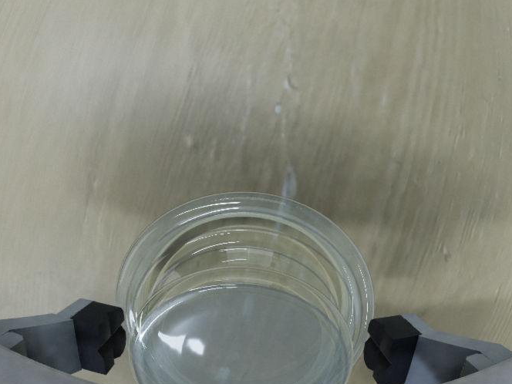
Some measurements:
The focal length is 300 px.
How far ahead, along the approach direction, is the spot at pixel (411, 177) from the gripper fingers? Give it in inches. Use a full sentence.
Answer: To be level with the spot at pixel (411, 177), the gripper must still advance 1.0 in.
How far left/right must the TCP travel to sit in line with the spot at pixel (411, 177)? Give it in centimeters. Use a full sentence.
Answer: Relative to the jaws, the side-to-side position of the spot at pixel (411, 177) is 6.7 cm to the right.
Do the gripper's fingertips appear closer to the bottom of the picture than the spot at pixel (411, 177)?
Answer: Yes.
